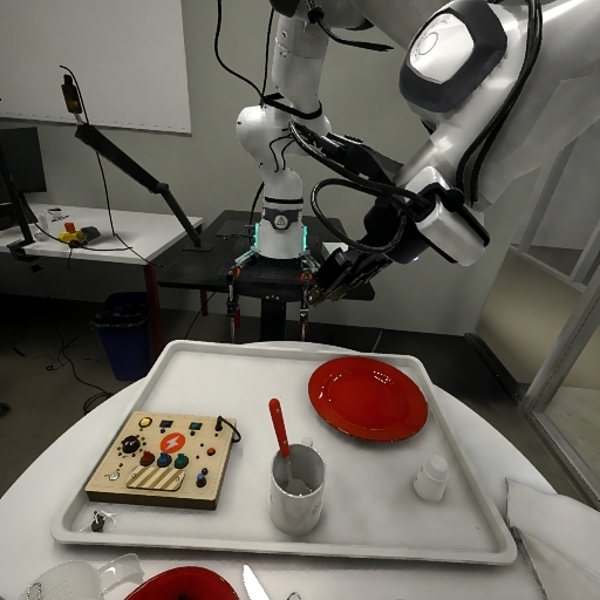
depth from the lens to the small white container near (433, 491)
Around 49.1 cm.
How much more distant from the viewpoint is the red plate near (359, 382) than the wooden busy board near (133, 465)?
Estimated 24.8 cm.
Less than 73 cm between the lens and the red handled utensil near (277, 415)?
Yes
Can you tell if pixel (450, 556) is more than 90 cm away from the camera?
No
